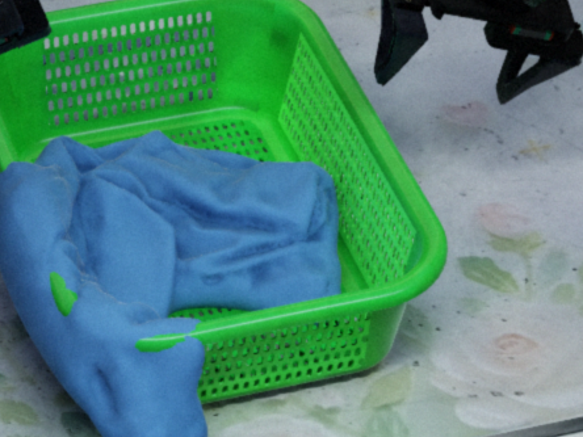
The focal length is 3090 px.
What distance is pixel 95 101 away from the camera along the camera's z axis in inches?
90.16

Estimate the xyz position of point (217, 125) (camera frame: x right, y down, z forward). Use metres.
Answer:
(-0.055, -0.070, 2.312)

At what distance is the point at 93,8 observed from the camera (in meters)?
2.26

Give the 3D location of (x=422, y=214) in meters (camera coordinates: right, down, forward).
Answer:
(0.088, -0.003, 2.082)

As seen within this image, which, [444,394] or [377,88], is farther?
[377,88]

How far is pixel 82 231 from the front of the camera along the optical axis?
7.006 ft

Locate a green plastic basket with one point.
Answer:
[246, 37]

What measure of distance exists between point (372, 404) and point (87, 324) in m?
0.22

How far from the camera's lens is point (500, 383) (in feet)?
6.89

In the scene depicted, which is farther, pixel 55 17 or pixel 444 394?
pixel 55 17

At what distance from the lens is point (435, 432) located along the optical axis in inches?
81.20

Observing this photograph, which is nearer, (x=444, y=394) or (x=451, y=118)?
(x=444, y=394)

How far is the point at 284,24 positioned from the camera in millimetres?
2279

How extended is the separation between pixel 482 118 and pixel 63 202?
15.42 inches

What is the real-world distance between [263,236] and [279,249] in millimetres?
14

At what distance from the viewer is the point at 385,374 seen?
6.909ft

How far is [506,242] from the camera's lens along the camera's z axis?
222.1cm

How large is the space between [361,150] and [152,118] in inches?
8.39
